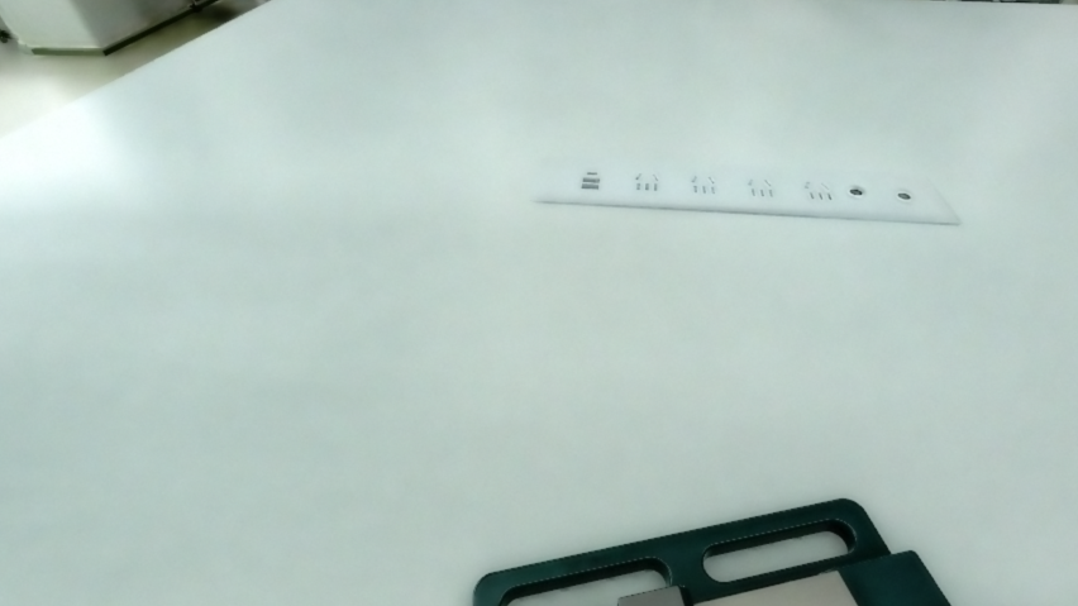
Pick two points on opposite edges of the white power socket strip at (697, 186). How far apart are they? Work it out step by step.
Real size: about 30.2 cm
Opposite edges: (535, 178), (946, 200)
Apparent size = sqrt((946 - 535)^2 + (200 - 178)^2) = 412 px
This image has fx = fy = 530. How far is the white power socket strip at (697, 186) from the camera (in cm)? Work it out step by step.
Depth = focal length * real size / apparent size = 530 * 30.2 / 412 = 38.8 cm
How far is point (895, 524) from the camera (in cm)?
21.1
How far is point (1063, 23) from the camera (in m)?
0.720
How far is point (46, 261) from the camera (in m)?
0.324
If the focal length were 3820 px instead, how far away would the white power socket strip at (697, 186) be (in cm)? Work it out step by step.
Depth = focal length * real size / apparent size = 3820 * 30.2 / 412 = 280.0 cm
